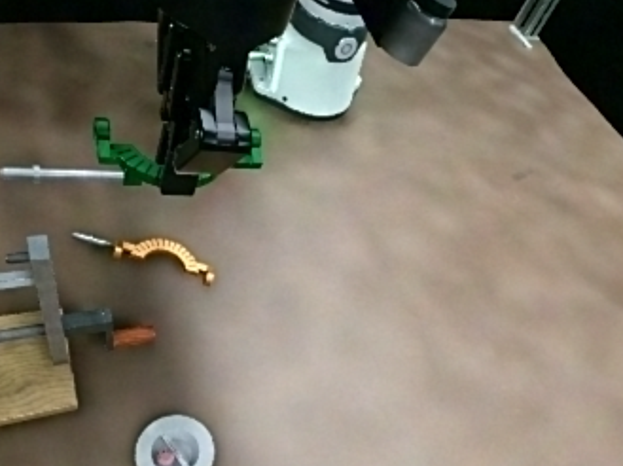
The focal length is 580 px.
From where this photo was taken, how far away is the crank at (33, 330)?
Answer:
approximately 518 mm
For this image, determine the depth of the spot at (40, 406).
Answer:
approximately 532 mm
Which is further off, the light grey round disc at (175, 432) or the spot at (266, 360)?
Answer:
the spot at (266, 360)
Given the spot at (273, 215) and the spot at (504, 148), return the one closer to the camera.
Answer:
the spot at (273, 215)
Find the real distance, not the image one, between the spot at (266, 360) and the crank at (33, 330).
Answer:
approximately 240 mm
